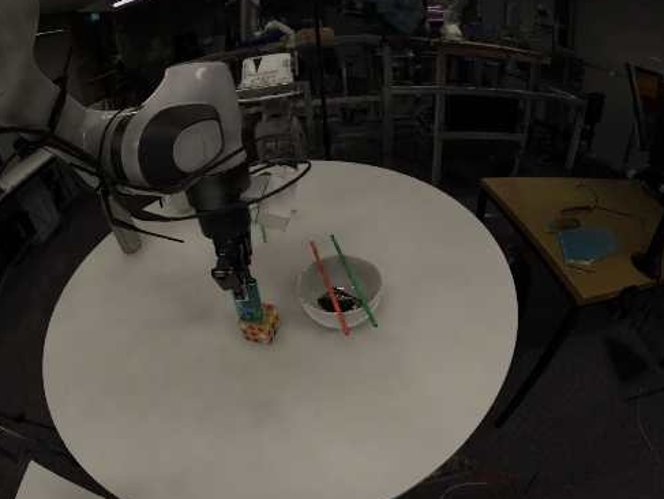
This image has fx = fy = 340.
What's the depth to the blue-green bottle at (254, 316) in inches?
21.7
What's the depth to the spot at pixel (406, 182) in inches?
42.3
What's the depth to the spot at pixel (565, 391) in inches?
44.4
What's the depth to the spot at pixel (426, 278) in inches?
27.8
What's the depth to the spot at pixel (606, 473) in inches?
31.3
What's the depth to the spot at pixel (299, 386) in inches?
20.5
